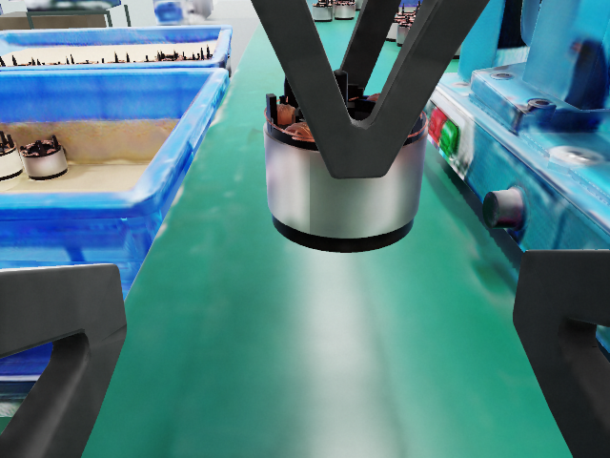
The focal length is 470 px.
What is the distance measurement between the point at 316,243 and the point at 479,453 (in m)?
0.088

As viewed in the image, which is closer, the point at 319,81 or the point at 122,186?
the point at 319,81

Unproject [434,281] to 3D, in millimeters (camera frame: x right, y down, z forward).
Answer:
(64, 26, 231)

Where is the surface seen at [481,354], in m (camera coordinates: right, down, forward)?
(0.071, 0.050, 0.188)

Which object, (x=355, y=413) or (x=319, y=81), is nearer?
(x=319, y=81)

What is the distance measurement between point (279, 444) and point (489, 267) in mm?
142

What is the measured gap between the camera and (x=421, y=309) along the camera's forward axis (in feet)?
0.697

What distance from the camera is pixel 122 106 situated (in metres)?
0.611

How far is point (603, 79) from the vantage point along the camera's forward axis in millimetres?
210

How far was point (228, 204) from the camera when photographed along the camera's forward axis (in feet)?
0.996

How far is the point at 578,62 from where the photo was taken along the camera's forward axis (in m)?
0.218

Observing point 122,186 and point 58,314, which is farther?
point 122,186

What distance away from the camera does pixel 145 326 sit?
8.09 inches

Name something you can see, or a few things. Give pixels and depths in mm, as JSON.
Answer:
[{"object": "wound stators", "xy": [50, 162], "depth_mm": 590}]

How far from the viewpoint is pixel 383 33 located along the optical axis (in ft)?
0.497

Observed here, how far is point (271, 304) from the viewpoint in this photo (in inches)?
8.54

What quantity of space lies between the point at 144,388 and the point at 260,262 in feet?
0.295
